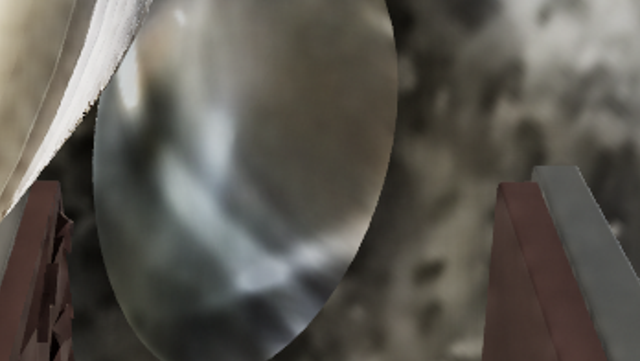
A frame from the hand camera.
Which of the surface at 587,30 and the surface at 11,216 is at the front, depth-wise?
The closer one is the surface at 11,216.
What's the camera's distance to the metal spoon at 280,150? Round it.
About 5 inches.
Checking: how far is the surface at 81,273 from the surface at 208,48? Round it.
Approximately 1 inch.
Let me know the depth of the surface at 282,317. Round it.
I'd estimate 5 inches.
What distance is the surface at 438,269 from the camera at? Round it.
5 inches.
